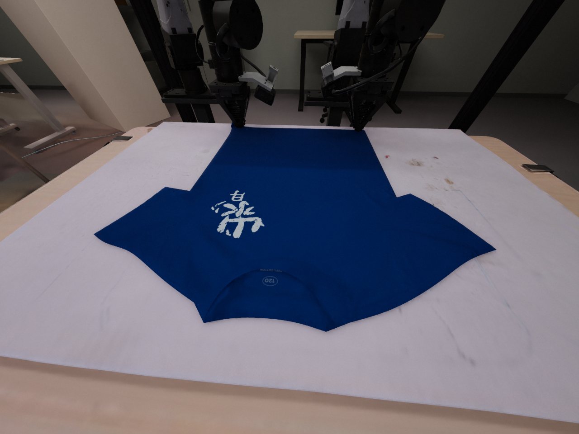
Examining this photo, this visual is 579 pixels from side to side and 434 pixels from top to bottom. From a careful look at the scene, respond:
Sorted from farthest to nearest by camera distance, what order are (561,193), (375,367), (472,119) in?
(472,119)
(561,193)
(375,367)

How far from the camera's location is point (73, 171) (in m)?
0.365

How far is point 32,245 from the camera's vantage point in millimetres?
224

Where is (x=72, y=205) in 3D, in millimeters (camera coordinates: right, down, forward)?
(-340, -18, 272)

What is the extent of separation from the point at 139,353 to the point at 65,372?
77 millimetres

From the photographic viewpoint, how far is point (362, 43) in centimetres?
42.4

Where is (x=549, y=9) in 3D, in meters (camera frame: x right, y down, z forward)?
(1.247, -0.997, 0.833)

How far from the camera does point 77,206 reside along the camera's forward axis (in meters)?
0.270

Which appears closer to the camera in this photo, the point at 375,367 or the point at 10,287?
the point at 375,367

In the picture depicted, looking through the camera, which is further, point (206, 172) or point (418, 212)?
point (206, 172)

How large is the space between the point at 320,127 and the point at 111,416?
55.6 centimetres

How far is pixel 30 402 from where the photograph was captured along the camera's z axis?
0.481ft

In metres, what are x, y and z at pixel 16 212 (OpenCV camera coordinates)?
(-0.454, -0.007, 0.289)

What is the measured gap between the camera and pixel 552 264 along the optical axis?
8.04 inches

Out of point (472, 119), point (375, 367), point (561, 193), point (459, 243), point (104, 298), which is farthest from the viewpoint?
point (472, 119)

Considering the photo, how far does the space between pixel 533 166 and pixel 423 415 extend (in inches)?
20.79

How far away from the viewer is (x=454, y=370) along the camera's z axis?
0.473ft

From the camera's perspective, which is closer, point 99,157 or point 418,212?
point 418,212

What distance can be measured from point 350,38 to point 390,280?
0.550 m

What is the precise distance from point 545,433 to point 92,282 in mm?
433

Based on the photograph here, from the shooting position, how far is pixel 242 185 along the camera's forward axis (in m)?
0.293

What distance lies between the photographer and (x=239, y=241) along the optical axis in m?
0.221

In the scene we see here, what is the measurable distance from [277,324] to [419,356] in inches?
4.95
